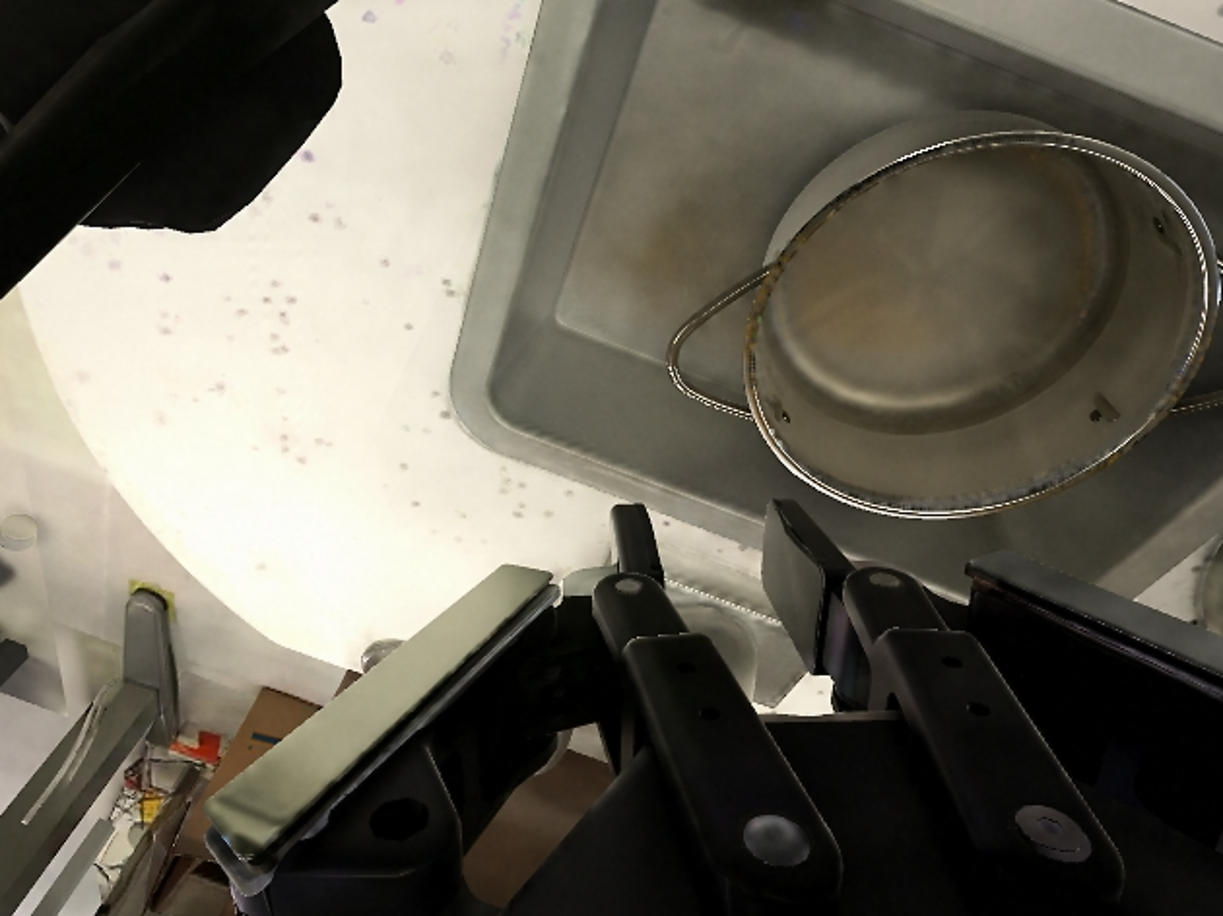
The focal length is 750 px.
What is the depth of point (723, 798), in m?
0.073
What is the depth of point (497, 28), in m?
0.196
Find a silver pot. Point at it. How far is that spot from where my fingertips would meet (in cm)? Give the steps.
Where the fingertips would meet: at (703, 536), depth ≈ 16.9 cm
Silver pot: at (1022, 241), depth ≈ 26.2 cm
Forward = object depth - fingertip depth = 26.2 - 16.9 = 9.3 cm
Right of the fingertips ≈ 12.9 cm
Down from the fingertips ≈ -9.5 cm
Straight-line distance = √(forward² + right² + down²) = √(9.3² + 12.9² + (-9.5)²) = 18.5 cm
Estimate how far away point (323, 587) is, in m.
0.353
